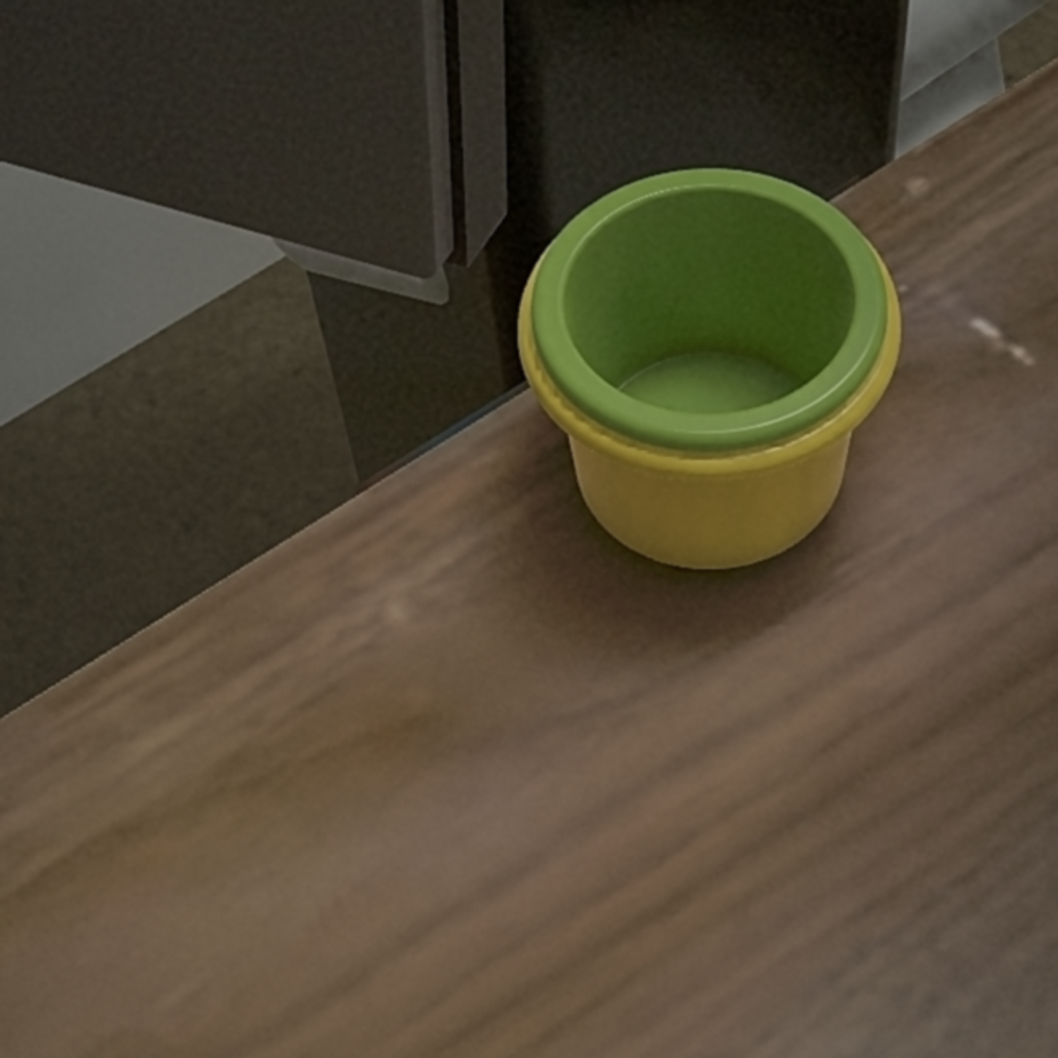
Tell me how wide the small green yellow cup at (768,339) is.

5.1 centimetres.

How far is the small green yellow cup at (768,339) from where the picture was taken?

34.3 centimetres.

